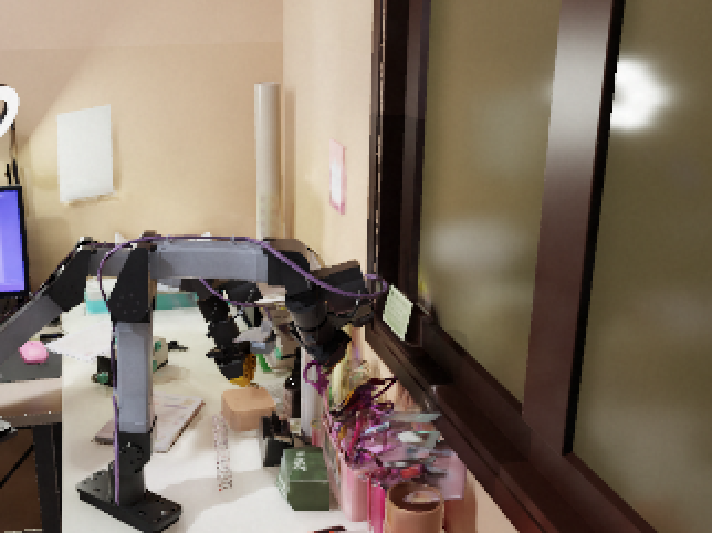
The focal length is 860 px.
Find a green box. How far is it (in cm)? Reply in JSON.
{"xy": [299, 474], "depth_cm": 146.8}
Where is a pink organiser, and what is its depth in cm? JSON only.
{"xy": [363, 487], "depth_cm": 141.4}
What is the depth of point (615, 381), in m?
0.998
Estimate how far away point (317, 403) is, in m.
1.658
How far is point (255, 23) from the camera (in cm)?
231.3
